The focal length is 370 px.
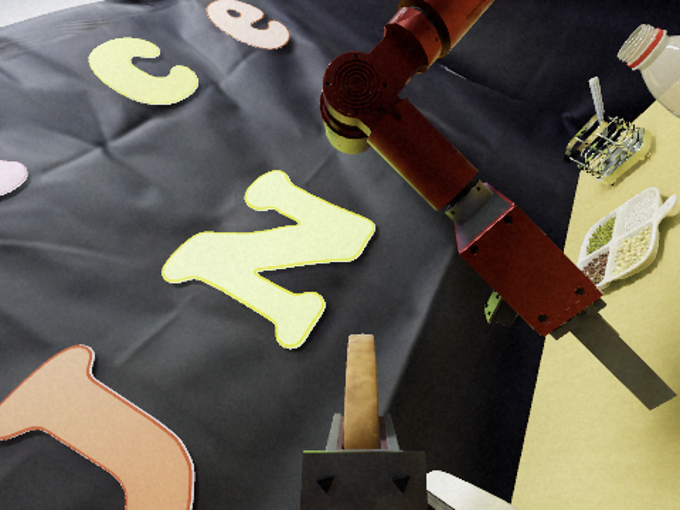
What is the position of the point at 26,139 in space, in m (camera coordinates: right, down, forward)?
(-0.598, -0.221, 0.745)

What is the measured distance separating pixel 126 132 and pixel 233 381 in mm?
607

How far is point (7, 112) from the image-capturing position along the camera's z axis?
2.499ft

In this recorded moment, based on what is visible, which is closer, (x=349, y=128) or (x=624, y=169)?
(x=349, y=128)

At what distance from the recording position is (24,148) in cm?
73.5

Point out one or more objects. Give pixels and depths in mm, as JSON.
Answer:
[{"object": "metal wire basket", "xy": [645, 138], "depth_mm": 614}, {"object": "white divided tray", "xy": [614, 244], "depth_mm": 533}, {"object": "bread slice", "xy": [360, 398], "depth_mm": 176}]

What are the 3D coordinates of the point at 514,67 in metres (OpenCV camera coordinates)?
(0.611, -0.651, 1.244)

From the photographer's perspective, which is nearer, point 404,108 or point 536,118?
point 404,108

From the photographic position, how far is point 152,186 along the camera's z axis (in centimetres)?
77.4

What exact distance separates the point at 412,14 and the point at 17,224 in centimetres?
68.5

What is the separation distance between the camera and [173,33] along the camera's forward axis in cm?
106.7

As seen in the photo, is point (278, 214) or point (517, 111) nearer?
point (278, 214)

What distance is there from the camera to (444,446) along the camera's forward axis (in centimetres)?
55.4

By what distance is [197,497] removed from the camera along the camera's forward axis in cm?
47.0

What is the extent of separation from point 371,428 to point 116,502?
17.97 inches

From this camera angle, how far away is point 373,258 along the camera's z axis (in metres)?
0.753

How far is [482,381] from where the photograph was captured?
642mm

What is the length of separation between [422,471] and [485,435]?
61.1 cm
